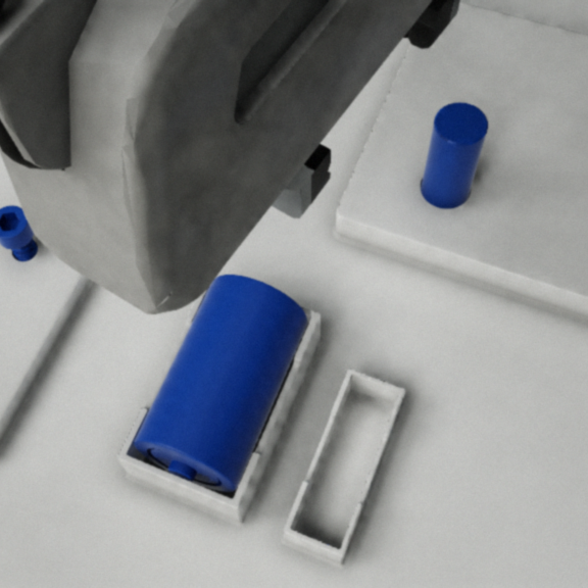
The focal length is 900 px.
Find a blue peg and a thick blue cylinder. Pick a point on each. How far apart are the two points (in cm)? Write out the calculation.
Blue peg: at (447, 183), depth ≈ 28.9 cm
Thick blue cylinder: at (235, 371), depth ≈ 26.1 cm
Difference across the image ≈ 8.9 cm
Depth difference = 28.9 - 26.1 = 2.8 cm
Straight-line distance = √(difference across the image² + depth difference²) = √(8.9² + 2.8²) = 9.3 cm
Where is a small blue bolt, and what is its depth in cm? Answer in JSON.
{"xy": [23, 248], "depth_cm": 30.5}
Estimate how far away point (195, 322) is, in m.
0.28
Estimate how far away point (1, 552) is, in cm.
27.5
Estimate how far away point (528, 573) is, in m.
0.26
